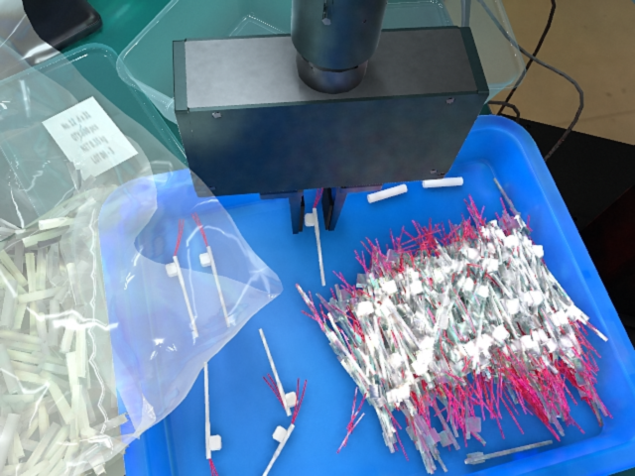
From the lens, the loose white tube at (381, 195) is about 44.3 cm away.
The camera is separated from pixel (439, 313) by 36.6 cm.
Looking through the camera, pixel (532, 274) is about 39.0 cm away.
